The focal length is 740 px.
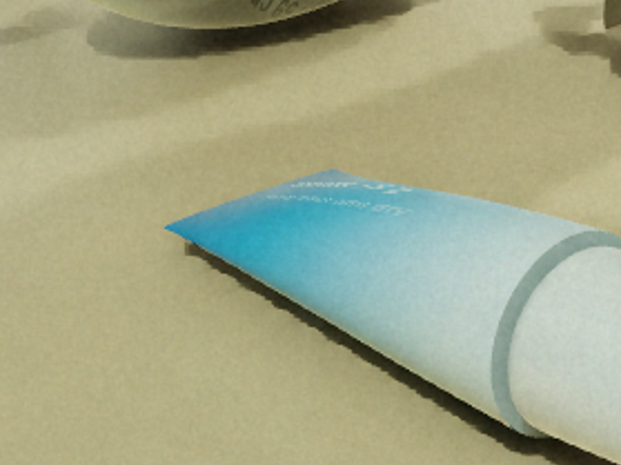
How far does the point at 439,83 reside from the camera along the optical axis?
0.267m

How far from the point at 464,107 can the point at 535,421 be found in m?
0.161

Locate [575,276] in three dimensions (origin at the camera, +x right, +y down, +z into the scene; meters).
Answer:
(0.035, 0.006, 0.093)

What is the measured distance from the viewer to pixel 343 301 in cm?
12.5

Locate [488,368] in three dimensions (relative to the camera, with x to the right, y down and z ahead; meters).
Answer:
(0.024, 0.018, 0.097)

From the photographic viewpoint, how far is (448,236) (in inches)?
4.39

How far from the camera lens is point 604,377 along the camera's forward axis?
83mm

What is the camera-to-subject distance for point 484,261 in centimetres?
10.2

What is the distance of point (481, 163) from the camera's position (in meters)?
0.203

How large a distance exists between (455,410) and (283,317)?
4.8 cm

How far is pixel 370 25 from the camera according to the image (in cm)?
35.4

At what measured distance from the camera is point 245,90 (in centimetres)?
30.2

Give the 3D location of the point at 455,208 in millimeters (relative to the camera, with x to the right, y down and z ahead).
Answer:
(24, -4, 120)

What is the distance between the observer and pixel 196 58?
35.6 centimetres
